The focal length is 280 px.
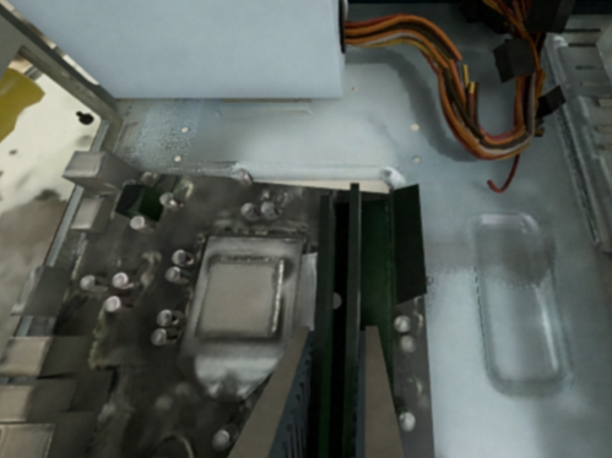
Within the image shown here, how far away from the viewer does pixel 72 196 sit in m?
0.18

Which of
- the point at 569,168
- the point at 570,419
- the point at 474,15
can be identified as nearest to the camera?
the point at 570,419

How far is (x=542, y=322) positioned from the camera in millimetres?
103

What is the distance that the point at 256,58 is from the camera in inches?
5.90

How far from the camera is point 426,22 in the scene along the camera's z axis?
4.90 inches

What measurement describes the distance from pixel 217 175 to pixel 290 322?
0.300ft

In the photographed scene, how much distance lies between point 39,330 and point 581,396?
23.0 cm

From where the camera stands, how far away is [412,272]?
0.10 metres

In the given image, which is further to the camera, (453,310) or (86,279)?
(86,279)

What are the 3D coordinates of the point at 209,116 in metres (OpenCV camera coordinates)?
(-0.050, -0.065, 0.180)

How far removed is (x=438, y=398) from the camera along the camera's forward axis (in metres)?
0.10

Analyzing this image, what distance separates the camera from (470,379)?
0.337ft

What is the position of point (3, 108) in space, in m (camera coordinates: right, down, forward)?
(-0.162, -0.068, 0.203)

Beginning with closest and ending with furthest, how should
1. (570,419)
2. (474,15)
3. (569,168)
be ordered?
(570,419) < (569,168) < (474,15)

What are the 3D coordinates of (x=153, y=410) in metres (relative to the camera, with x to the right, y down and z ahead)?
(-0.053, 0.070, 0.125)

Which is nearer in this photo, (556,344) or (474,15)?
(556,344)

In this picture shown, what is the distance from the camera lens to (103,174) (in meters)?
0.15

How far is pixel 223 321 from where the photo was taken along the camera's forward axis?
12.3 cm

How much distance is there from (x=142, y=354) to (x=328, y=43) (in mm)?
159

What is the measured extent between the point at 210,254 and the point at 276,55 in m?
0.10

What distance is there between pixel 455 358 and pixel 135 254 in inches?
5.91

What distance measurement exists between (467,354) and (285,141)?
140 mm

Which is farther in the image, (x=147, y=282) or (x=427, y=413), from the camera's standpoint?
(x=147, y=282)
